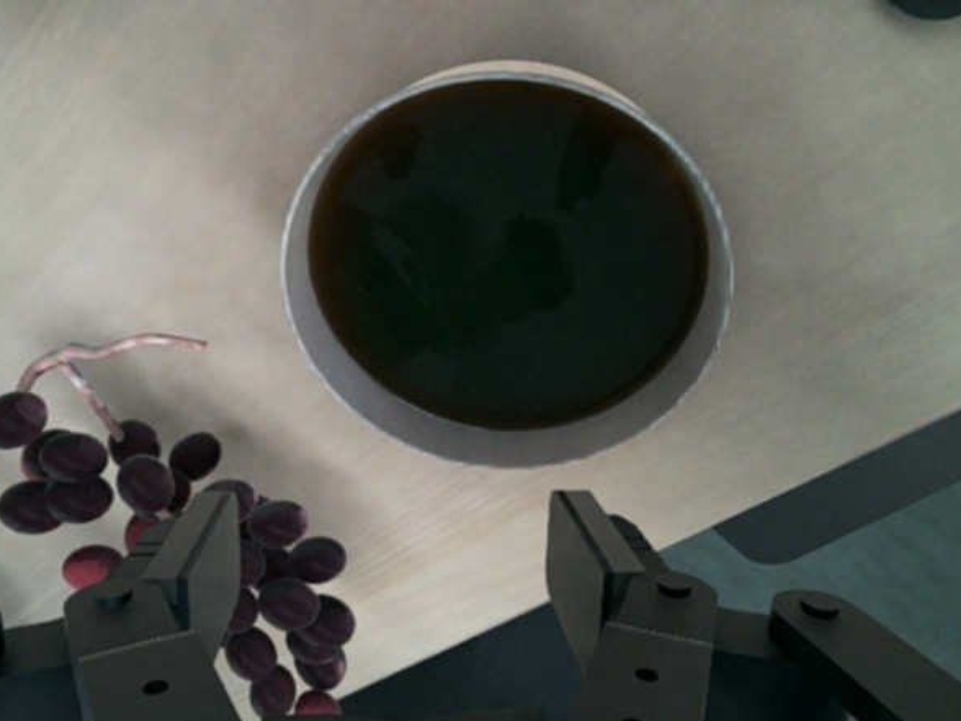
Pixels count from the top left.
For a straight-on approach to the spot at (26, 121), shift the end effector 0.114 meters left and 0.086 meters up.
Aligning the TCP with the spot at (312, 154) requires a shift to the left.
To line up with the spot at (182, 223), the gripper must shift left.
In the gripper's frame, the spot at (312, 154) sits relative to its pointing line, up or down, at 0.076 meters up.
